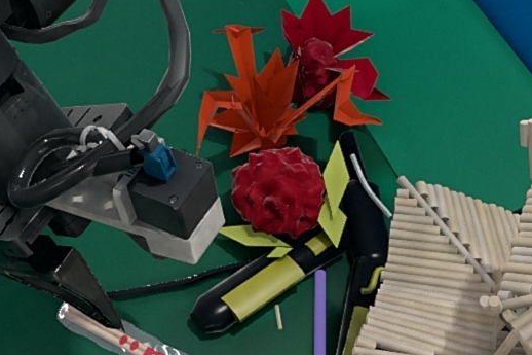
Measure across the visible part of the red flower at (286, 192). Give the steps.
Real span ≈ 7.4 cm
Edge pixels: (232, 192), (342, 194)
Apparent span = √((342 - 232)² + (194 - 192)²) = 110 px
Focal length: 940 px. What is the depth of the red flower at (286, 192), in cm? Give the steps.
Distance = focal length · real span / apparent span = 940 · 7.4 / 110 = 63.2 cm
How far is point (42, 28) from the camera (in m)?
0.47
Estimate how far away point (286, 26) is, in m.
0.69
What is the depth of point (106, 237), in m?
0.65
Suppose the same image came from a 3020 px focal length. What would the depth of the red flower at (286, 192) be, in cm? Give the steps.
Distance = focal length · real span / apparent span = 3020 · 7.4 / 110 = 203.2 cm
